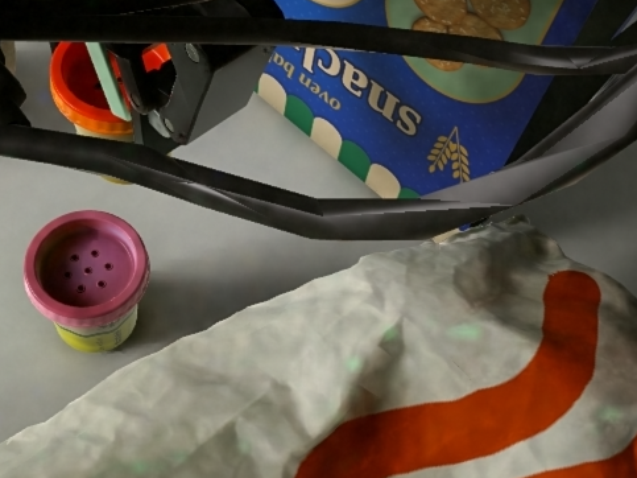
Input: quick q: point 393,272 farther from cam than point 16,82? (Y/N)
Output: Y
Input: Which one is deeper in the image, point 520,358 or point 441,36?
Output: That's point 520,358.
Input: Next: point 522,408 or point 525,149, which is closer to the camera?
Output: Should be point 522,408.
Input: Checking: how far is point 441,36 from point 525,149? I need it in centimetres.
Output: The distance is about 34.3 cm.
